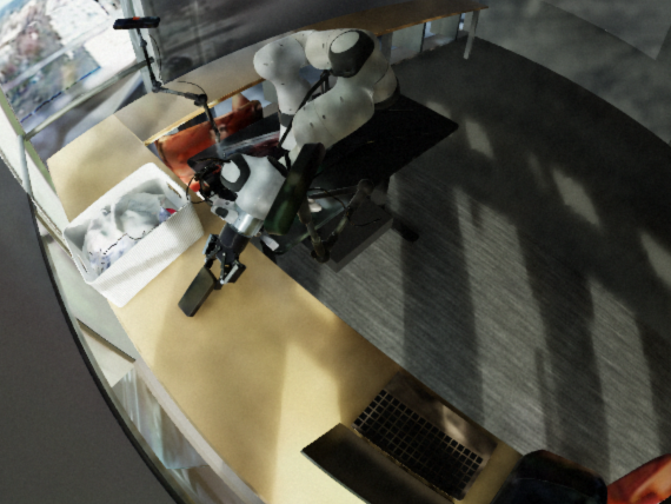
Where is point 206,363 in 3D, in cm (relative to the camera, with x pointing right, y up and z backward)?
(-32.4, -27.9, -78.0)

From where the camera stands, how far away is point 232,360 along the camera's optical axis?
2.580 ft

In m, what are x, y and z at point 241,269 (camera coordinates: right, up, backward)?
(-0.227, -0.042, -0.803)

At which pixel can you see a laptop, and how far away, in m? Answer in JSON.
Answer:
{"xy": [452, 453], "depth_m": 0.640}

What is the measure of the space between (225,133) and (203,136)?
0.111 m

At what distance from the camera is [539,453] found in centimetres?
59.2

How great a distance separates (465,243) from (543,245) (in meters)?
0.567

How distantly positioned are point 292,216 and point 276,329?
41.9 cm

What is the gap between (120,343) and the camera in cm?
132.0

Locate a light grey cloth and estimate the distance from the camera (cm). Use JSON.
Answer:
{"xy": [137, 210], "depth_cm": 89.2}

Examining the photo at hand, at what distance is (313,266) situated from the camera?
1.830m

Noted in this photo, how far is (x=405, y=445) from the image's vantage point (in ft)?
2.157

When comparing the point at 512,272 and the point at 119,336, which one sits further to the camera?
the point at 512,272

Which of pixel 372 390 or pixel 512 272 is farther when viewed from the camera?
pixel 512 272

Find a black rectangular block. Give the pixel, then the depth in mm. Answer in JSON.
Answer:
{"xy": [193, 304], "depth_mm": 829}

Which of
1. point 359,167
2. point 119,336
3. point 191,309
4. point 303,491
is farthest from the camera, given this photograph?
point 119,336

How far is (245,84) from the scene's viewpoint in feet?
5.164

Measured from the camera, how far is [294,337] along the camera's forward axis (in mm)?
825

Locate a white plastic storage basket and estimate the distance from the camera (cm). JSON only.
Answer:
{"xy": [153, 253], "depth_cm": 86.5}

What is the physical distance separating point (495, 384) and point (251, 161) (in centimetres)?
145.8

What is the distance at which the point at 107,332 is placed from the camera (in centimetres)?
122.3
